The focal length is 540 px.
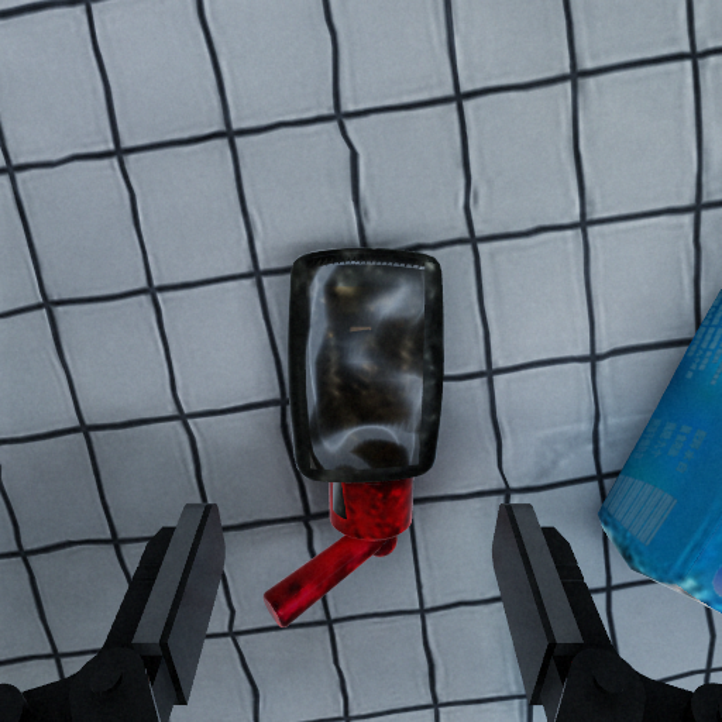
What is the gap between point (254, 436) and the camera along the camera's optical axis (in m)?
0.203

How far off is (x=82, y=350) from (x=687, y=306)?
21.8cm

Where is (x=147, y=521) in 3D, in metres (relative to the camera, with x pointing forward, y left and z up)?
(0.211, 0.083, -0.063)

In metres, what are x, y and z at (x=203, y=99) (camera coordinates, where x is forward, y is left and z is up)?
(0.179, 0.052, 0.087)

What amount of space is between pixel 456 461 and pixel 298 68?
0.148 metres

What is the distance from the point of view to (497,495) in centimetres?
20.7

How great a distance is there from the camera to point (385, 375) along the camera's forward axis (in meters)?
0.166

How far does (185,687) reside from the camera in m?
0.110

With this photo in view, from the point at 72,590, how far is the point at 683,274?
0.262 m

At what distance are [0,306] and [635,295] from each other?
0.741ft

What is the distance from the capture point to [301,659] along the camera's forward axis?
224 millimetres

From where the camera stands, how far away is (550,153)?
0.181 m

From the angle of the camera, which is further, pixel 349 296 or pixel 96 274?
pixel 96 274

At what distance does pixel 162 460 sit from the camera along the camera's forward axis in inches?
8.10

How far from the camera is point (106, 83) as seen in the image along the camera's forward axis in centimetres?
17.9

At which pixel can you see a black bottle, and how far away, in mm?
(354, 360), 165 mm

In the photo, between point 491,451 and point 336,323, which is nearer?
point 336,323

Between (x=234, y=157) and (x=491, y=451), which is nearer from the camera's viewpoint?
(x=234, y=157)
